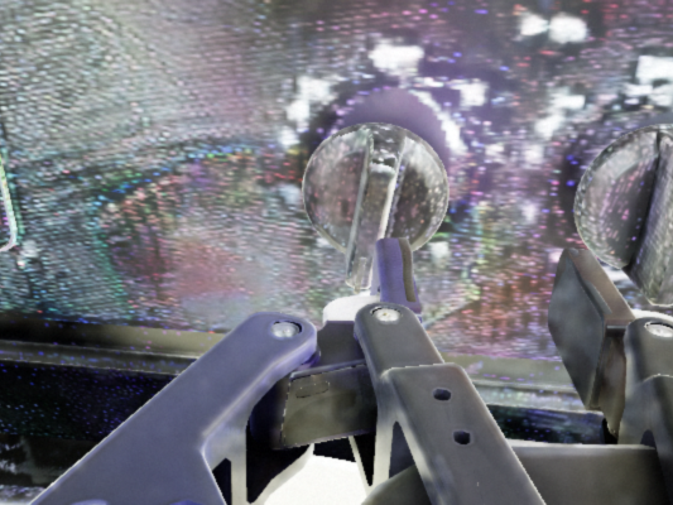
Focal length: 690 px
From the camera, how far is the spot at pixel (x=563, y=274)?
About 16.2 cm.
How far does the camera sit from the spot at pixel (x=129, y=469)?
About 8.6 cm.
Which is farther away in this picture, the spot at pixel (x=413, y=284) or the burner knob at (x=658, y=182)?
The burner knob at (x=658, y=182).
